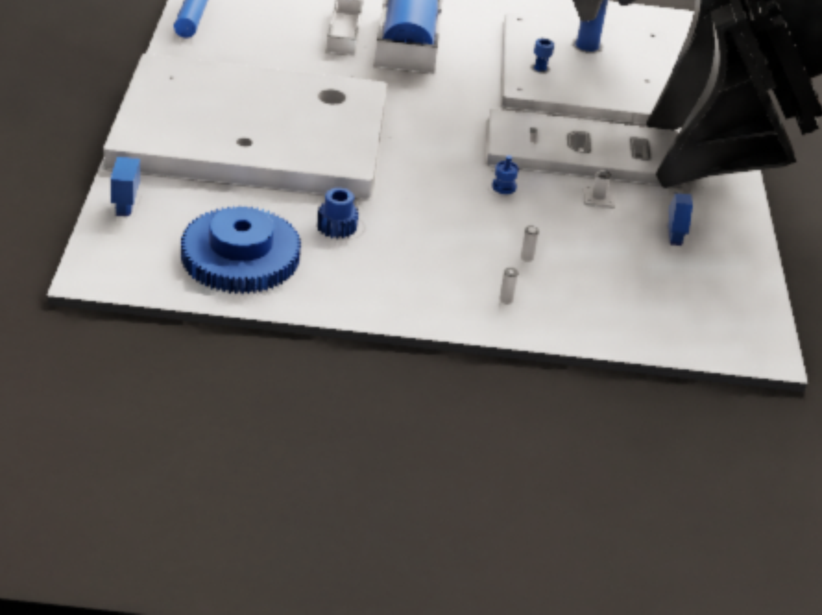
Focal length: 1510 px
Hey, how wide's the large blue gear located at (220, 255)? Round it. -> 6 centimetres.
Looking at this photo, is the blue rectangular block located at (119, 189) or the wide blue cylinder located at (399, 24) farther from where the picture was taken? -> The wide blue cylinder.
Estimate how far the blue rectangular block located at (119, 189) lies from the wide blue cylinder located at (399, 24) in the physical scene. Round it. -> 23 centimetres.
Of the two, the large blue gear located at (220, 255) and the narrow blue cylinder located at (196, 4), which is closest to the camera? -> The large blue gear.
